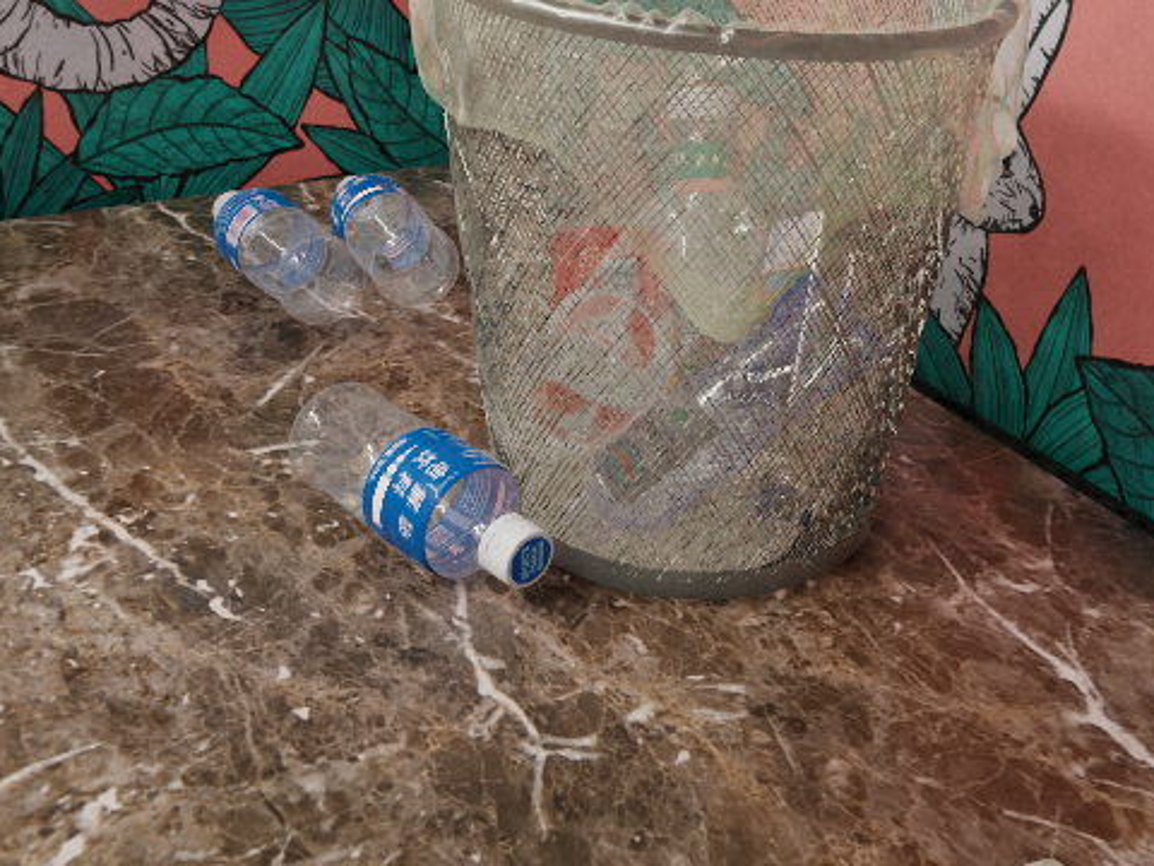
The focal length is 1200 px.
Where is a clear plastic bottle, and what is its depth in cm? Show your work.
Position in the image: (460, 489)
Edges: (365, 524), (435, 425)
Size in pixels = √((435 - 365)² + (524 - 425)²) = 121 px
Real size ≈ 6.0 cm
Depth = focal length × real size / size in pixels = 1200 × 6.0 / 121 = 59.5 cm
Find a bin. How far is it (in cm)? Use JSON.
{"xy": [866, 470], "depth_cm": 61.5}
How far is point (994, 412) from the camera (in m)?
0.822
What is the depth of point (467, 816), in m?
0.475
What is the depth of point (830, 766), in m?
0.514
